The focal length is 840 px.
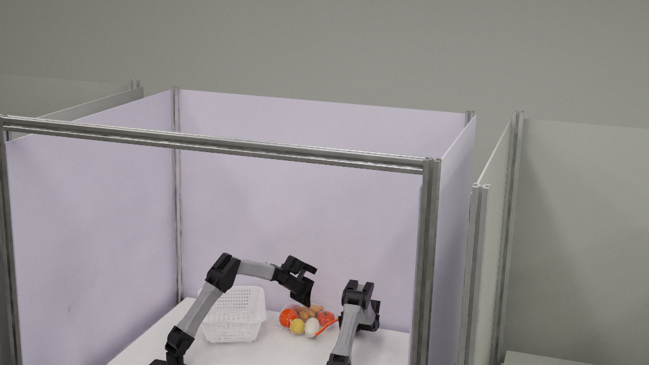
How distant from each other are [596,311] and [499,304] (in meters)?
0.36

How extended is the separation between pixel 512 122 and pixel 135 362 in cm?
164.6

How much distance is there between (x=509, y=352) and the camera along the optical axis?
3.29 meters

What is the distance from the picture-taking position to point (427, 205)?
2.17m

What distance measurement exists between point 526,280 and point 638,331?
17.56 inches

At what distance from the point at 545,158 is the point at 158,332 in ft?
5.42

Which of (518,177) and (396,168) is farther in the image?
(518,177)

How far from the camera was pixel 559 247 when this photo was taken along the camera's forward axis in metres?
3.16

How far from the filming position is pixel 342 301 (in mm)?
2994

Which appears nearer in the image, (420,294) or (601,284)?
(420,294)

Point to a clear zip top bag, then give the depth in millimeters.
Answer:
(296, 319), 3368 millimeters

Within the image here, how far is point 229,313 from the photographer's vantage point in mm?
3542

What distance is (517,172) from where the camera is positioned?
3087 mm

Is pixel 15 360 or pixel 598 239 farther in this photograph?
pixel 598 239

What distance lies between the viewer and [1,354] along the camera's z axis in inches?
110.54

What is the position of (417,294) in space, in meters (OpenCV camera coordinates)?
(0.247, 0.297, 2.232)

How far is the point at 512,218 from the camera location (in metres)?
3.14

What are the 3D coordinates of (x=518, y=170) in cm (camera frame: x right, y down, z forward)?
(71.2, -4.3, 308.7)

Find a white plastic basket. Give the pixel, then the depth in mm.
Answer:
(209, 328), 3248 mm
